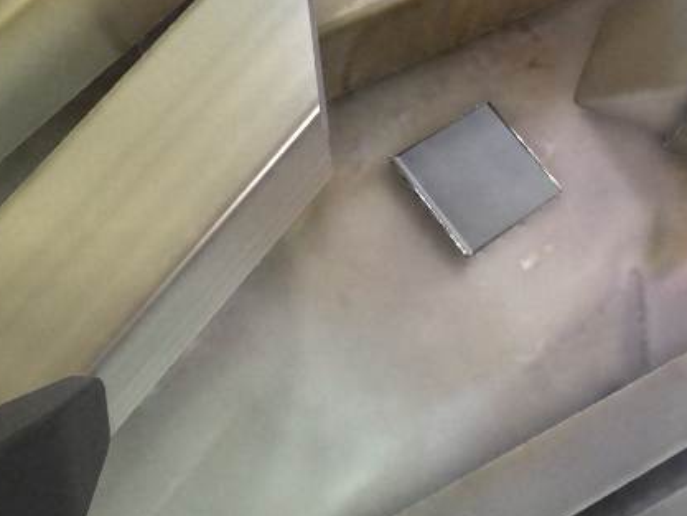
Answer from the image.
The estimated depth of the mitre offcut at <656, 46> from the camera is 29.5 centimeters.
Comparing the spot at <437, 177> with the spot at <17, 370>, the nearer to the camera is the spot at <17, 370>.
The spot at <17, 370> and the mitre offcut at <656, 46> sit about 23.3 centimeters from each other.
The z-distance from the camera to the spot at <297, 325> is 29.5 centimeters.
Relative to the camera, the spot at <391, 81> sits at a depth of 32.0 centimeters.
From the viewpoint of this photo, the spot at <676, 508> is 26.0 centimeters away.
The spot at <147, 139> has a depth from the camera of 21.5 centimeters.
A straight line from the spot at <391, 81> to the spot at <119, 267> would be 15.1 centimeters long.
